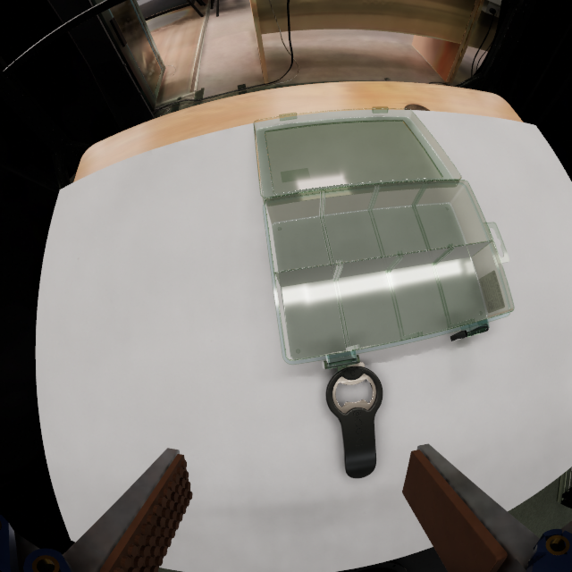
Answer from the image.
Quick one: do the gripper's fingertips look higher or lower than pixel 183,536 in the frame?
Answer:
Higher.
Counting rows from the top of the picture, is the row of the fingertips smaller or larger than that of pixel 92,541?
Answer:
Smaller.
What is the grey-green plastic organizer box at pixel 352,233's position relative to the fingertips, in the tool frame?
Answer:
56 mm to the right, 116 mm up, 155 mm forward.
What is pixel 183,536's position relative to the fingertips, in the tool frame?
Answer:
103 mm to the left, 173 mm down, 90 mm forward.
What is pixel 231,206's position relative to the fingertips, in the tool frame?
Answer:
60 mm to the left, 149 mm up, 175 mm forward.
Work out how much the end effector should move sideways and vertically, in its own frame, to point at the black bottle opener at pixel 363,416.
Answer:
55 mm to the right, 33 mm down.
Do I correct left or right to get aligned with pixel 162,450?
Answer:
Left.
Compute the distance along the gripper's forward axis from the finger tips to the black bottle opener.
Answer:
105 mm.
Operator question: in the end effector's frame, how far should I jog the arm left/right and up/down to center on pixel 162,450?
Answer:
117 mm to the left, 81 mm down.
